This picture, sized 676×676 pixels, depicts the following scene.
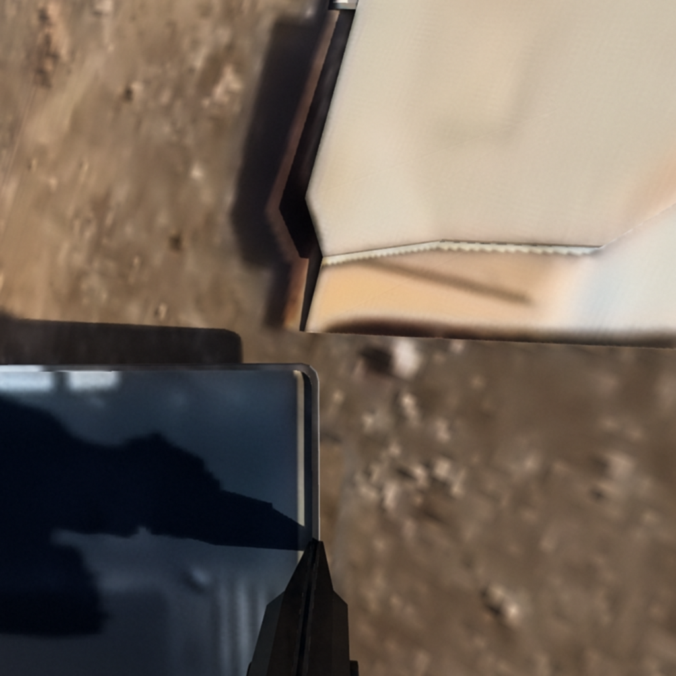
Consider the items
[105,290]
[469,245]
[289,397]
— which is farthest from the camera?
[105,290]

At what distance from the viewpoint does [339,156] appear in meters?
0.145

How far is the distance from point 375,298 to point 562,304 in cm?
9.9

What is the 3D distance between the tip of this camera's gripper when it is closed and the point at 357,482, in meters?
0.045

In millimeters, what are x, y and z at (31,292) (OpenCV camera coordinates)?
(-275, -41, 217)

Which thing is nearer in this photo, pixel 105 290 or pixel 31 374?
pixel 31 374

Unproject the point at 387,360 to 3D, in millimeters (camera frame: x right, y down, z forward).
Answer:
(31, 14, 152)

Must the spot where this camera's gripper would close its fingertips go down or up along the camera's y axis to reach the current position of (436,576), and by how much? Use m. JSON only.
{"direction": "down", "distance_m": 0.044}

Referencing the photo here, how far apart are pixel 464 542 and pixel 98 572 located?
7.41 inches

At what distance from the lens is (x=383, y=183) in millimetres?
140

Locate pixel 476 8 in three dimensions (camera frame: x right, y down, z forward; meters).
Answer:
(0.078, -0.185, 0.136)

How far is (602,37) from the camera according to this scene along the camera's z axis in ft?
0.403

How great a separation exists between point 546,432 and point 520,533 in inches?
2.31

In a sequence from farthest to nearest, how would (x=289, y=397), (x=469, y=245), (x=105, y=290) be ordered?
(x=105, y=290)
(x=469, y=245)
(x=289, y=397)

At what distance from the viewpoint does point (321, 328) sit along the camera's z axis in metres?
0.157

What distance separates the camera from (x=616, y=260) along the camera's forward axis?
125 millimetres

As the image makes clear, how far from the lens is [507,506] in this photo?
0.447ft

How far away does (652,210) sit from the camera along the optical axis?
4.68 inches

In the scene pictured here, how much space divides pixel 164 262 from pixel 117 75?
168mm

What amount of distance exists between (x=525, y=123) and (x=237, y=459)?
0.226 meters

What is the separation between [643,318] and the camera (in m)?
0.122

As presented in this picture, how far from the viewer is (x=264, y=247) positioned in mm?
171

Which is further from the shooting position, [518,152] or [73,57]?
[73,57]

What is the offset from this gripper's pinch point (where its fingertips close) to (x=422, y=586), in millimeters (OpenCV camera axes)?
(61, 52, 30)

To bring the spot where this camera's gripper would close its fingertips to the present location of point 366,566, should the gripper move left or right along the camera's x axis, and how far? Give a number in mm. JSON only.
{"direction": "right", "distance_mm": 28}

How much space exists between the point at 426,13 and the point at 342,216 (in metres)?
0.126

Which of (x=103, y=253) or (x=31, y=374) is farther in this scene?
(x=103, y=253)
